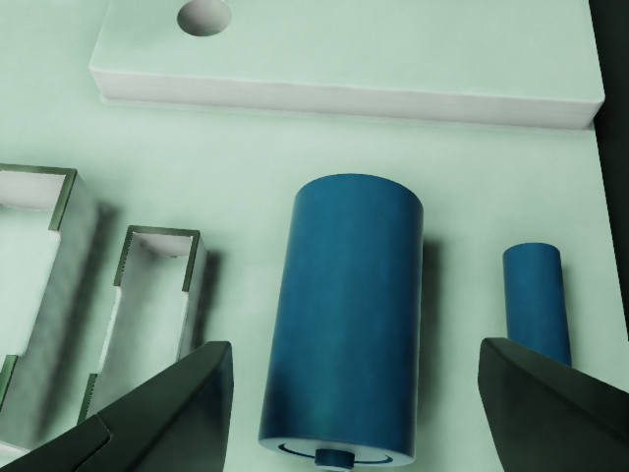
Q: side-to-side offset of the point at 428,97 from fingertips
Use inches. Roughly is fine.
A: right by 1
Q: If I wanted my jaws lined up with the point at 30,161, how far would I slide sideways (inches)? Roughly is fine.
A: left by 4
Q: whats the distance to the blue thick cylinder seen at 374,240 from the gripper fingers
Use inches. Roughly is fine. Digits only.
A: 1
Q: How far away along the pointing direction is the point at 30,161 from the gripper fingertips (inches)? Roughly is fine. Digits only.
A: 3
Q: how far do the fingers have to go forward to get to the point at 428,97
Use inches. Roughly is fine. Digits only.
A: 3
Q: In the gripper's camera frame: up or down to point at the point at 30,161?
A: up
